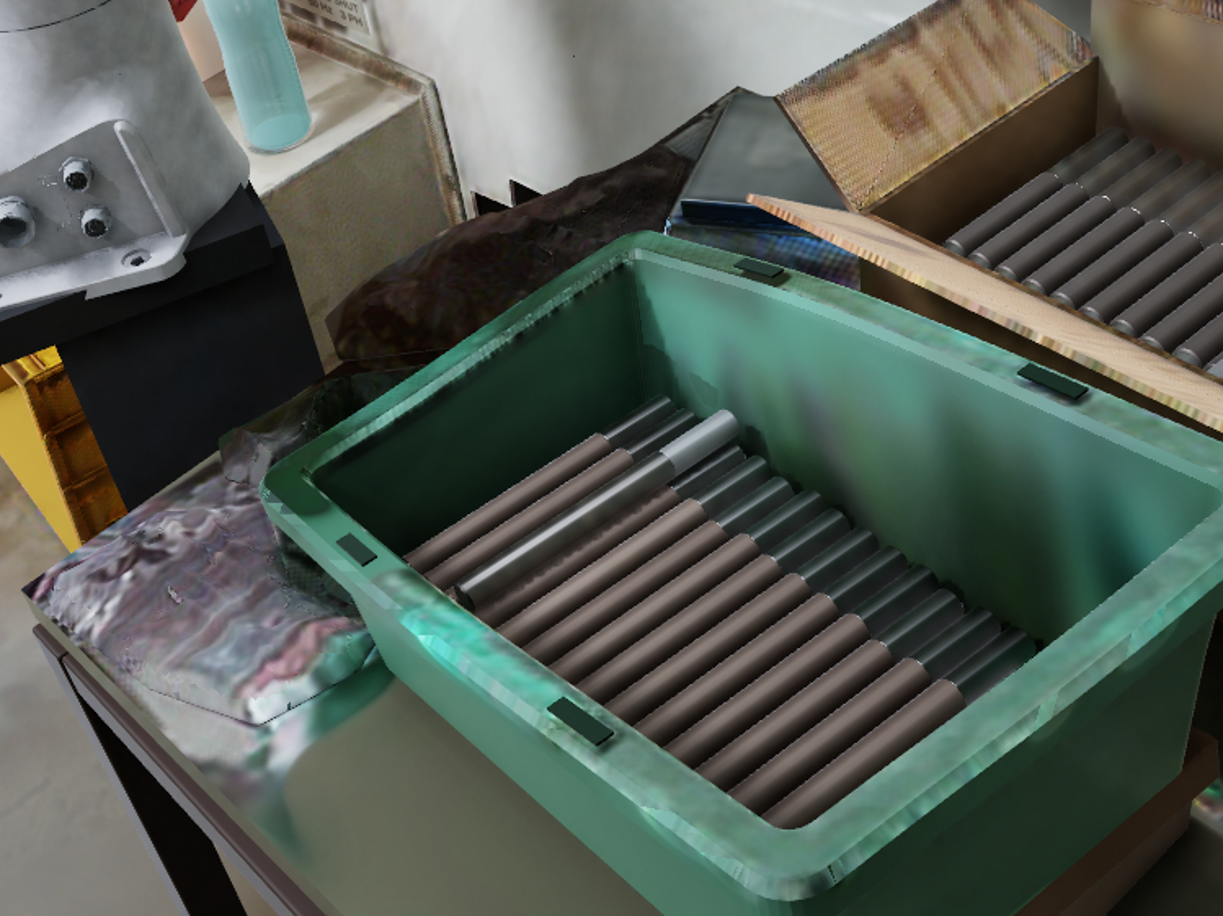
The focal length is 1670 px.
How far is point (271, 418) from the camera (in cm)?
81.5
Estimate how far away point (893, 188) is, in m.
0.679
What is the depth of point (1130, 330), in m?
0.627
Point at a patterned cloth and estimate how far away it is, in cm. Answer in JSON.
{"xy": [208, 634], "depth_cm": 71.0}
